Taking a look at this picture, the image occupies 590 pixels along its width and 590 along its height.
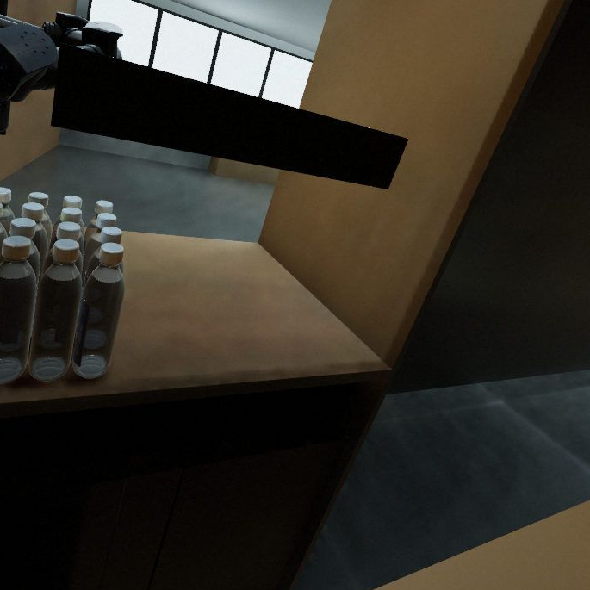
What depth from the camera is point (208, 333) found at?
0.675 meters

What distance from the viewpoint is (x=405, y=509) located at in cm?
170.1

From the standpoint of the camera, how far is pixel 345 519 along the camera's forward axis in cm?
153.8

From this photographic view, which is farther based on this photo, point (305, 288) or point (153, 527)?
point (305, 288)

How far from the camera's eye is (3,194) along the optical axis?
40.4cm

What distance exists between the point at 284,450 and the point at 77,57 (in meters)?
0.815

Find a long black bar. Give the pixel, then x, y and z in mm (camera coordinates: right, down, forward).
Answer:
(189, 127), at (-121, -197, 330)

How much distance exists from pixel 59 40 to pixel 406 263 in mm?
1040

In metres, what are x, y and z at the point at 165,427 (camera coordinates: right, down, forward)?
(-0.254, 0.225, 0.659)

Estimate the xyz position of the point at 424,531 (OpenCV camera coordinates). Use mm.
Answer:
(369, 742, 1667)

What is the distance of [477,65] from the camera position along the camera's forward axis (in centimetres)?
62.1

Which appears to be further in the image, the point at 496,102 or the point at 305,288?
the point at 305,288

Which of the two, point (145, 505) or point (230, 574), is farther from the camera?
point (230, 574)

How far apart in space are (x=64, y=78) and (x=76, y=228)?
0.751ft

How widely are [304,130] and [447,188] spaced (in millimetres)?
379

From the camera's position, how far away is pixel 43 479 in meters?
0.551

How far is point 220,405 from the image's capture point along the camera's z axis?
2.314 feet

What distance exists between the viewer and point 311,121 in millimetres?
416
